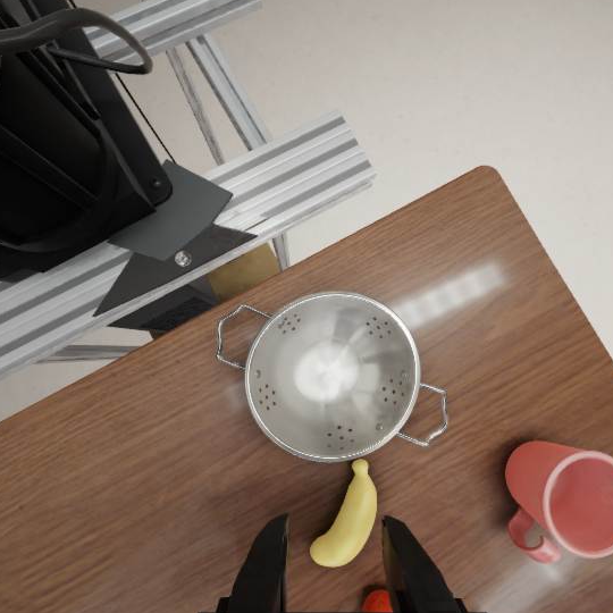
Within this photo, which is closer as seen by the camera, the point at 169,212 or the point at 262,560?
the point at 262,560

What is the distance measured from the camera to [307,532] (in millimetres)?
175

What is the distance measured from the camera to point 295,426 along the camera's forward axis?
16.8 cm

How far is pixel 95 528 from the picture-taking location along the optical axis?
175 mm

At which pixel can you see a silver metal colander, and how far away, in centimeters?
(311, 388), 18.6 centimeters

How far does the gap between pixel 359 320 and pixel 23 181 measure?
18.2cm

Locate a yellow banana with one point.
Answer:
(354, 514)

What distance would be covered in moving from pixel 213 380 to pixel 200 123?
564 mm

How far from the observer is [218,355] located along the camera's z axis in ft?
0.522

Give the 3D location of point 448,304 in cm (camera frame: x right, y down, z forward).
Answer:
(11.0, 0.0, 20.3)

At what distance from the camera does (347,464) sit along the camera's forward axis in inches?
7.20

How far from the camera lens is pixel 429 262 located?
0.681 feet

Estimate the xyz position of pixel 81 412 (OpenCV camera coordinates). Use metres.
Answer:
(-0.150, 0.073, 0.187)

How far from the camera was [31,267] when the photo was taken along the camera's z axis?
7.41 inches

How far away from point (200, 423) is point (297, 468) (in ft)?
0.244

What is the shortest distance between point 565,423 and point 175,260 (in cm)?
31.3

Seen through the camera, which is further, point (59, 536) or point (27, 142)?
point (59, 536)

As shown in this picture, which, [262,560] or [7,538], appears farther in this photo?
[7,538]

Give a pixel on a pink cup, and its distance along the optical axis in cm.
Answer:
(572,487), 17.1 cm

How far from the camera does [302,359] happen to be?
189 mm
